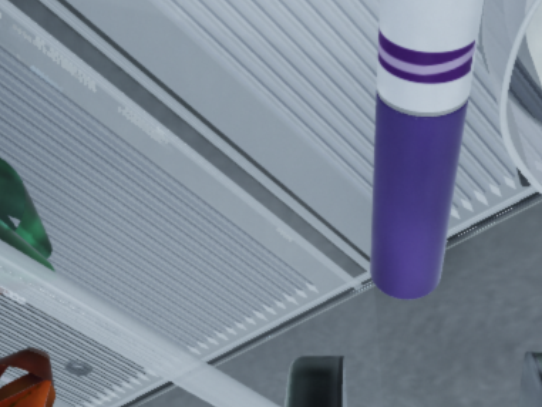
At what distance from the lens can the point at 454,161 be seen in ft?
0.35

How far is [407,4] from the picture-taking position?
0.285ft

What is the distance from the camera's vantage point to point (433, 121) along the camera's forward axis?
0.10 metres

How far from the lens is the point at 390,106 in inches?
3.93

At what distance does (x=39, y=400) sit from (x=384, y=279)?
86mm

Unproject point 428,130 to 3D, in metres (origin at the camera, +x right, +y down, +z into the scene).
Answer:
(0.024, -0.011, 0.099)

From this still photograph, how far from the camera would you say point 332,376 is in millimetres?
82

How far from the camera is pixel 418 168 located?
105 mm

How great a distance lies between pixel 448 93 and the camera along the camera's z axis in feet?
0.31

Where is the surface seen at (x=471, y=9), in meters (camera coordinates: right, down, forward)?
(0.027, -0.026, 0.087)

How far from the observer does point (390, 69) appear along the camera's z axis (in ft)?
0.31

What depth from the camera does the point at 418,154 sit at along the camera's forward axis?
103mm

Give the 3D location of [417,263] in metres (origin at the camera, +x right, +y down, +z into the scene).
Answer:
(0.027, 0.011, 0.121)
